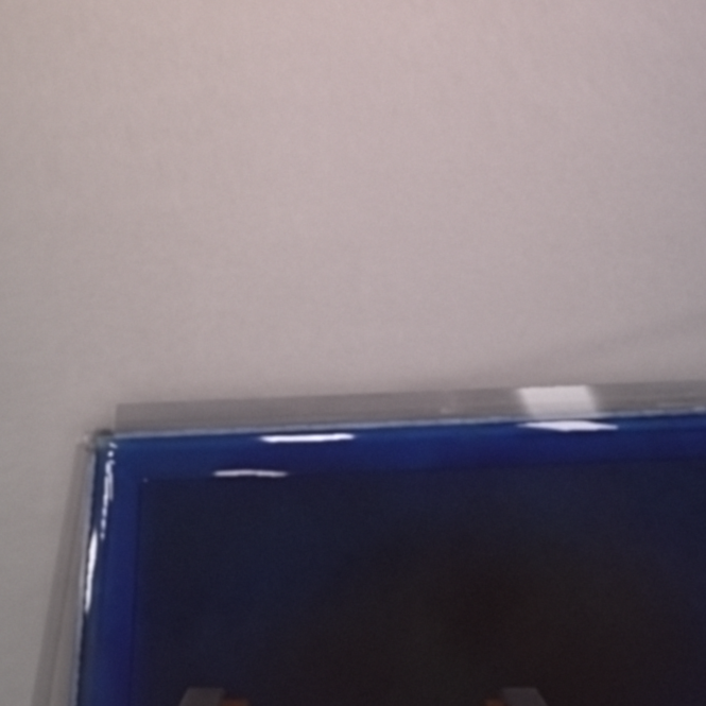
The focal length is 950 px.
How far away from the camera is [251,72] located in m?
0.237

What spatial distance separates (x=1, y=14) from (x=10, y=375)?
0.108 metres

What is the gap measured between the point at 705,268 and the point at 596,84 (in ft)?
0.188

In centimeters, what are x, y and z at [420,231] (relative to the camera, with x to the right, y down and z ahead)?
(1.5, -2.7, 21.4)

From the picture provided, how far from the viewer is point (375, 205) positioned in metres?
0.218

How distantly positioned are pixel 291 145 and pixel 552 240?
0.065 metres

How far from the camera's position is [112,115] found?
0.753 feet

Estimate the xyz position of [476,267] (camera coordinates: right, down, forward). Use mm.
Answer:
(27, -19, 210)

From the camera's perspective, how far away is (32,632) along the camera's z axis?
169 mm

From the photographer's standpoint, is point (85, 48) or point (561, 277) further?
point (85, 48)

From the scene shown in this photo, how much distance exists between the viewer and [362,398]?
0.183 m

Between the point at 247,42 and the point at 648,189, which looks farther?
the point at 247,42

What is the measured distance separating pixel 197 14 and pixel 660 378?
0.487 ft

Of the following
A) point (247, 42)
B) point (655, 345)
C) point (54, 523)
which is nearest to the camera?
point (54, 523)

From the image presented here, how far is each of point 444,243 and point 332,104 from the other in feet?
0.159

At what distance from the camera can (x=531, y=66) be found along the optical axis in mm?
240

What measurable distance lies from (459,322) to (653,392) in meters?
0.042

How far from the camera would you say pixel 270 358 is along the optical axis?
0.197m

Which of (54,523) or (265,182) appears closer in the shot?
(54,523)

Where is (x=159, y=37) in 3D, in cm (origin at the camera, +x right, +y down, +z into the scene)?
(-5.0, -8.1, 24.3)

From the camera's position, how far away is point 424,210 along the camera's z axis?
8.55 inches

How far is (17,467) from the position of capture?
0.184 m

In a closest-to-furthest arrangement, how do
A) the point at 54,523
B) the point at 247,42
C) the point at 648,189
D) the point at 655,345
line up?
the point at 54,523, the point at 655,345, the point at 648,189, the point at 247,42
